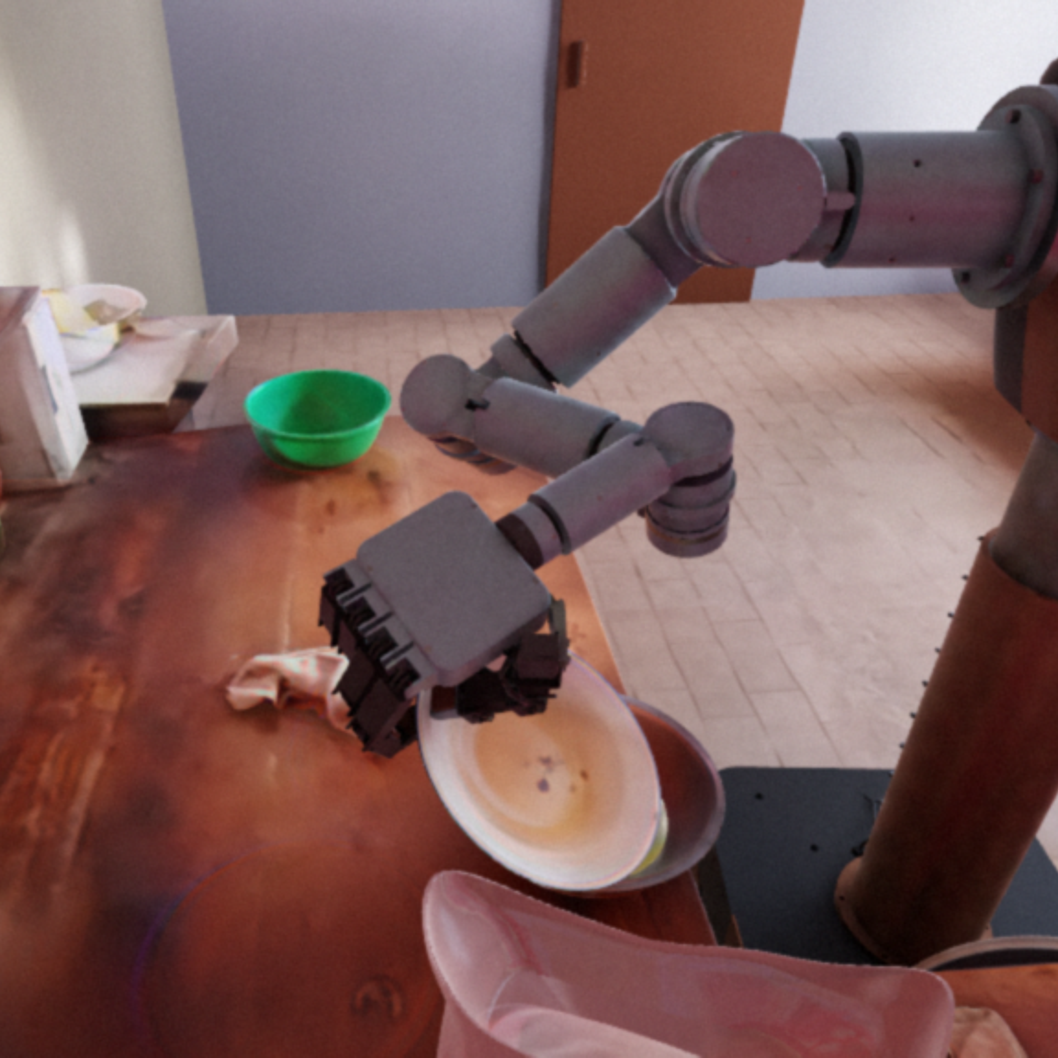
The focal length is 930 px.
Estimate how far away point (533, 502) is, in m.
0.637
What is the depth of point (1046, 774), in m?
0.979
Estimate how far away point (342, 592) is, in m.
0.600
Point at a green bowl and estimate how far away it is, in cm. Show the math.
Position in the image: (300, 406)
Opposite edges: (248, 420), (383, 420)
Size in the image = 383 − 248 = 135 px
Actual size ≈ 19.3 cm
Depth = focal length × actual size ÷ size in the image = 930 × 19.3 ÷ 135 = 133.0 cm
